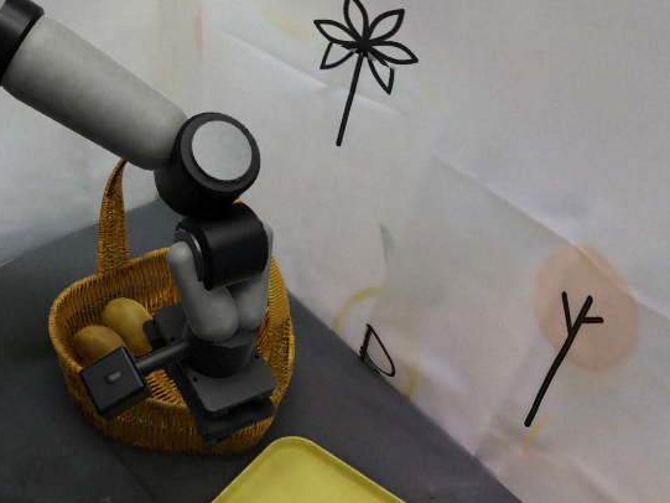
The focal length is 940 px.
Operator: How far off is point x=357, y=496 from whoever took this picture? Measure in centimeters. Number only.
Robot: 92.6
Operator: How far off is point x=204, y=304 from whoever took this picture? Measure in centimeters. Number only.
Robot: 68.1
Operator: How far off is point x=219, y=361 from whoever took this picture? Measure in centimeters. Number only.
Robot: 71.7
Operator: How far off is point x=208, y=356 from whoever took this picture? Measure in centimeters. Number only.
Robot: 71.3
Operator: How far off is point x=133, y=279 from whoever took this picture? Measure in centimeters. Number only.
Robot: 103.4
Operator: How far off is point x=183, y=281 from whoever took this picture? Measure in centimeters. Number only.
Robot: 67.3
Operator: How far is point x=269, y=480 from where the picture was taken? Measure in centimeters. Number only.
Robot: 92.4
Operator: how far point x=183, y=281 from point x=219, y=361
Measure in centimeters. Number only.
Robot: 7.9
